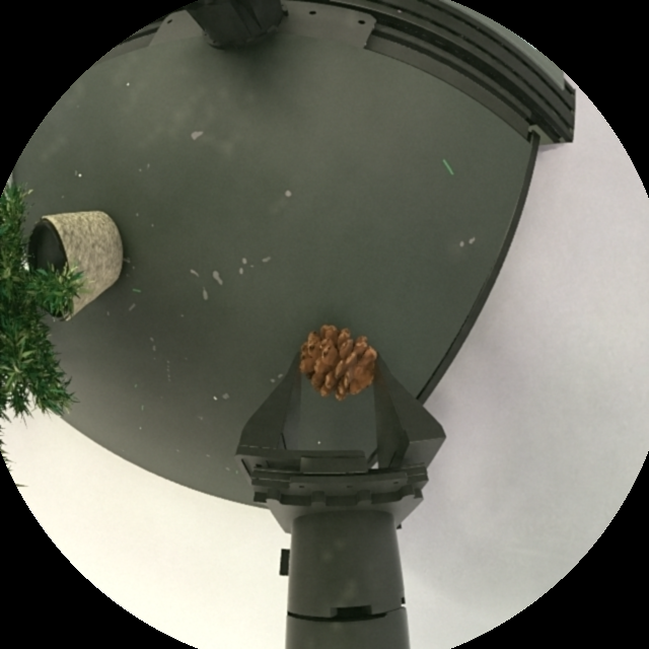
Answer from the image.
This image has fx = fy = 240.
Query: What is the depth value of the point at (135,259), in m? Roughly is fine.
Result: Approximately 0.16 m.
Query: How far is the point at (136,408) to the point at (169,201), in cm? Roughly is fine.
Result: Looks like 29 cm.
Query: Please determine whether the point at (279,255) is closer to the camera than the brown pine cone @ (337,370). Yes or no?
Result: No.
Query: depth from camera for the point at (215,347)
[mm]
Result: Somewhere near 205 mm.
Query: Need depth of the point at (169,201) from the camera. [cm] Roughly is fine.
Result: Close to 14 cm.
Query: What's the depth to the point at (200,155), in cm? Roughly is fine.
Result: Its depth is about 13 cm.
